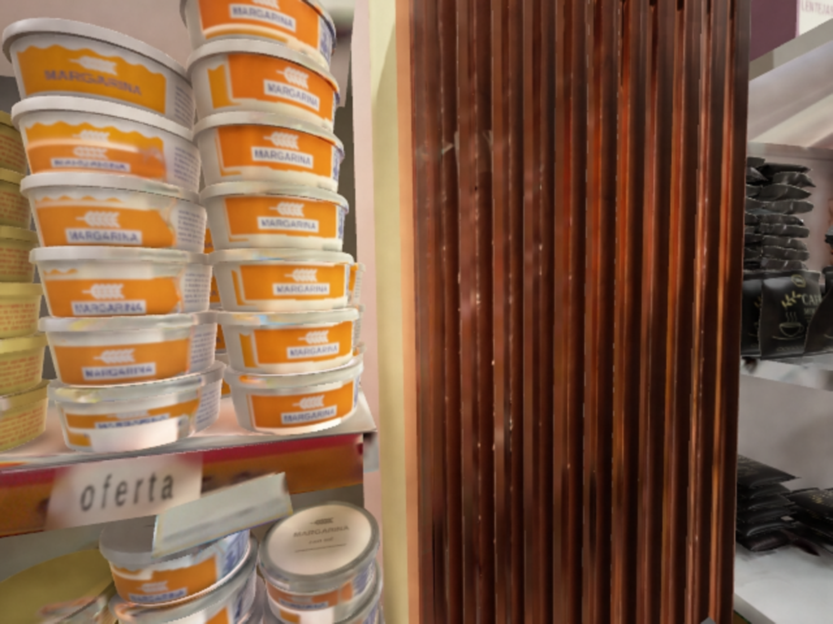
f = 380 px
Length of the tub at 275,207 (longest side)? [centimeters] Around 10.5 cm, longest side.
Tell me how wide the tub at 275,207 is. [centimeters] That'd be about 4.7 cm.
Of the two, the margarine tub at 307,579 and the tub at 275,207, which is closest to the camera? Should be the tub.
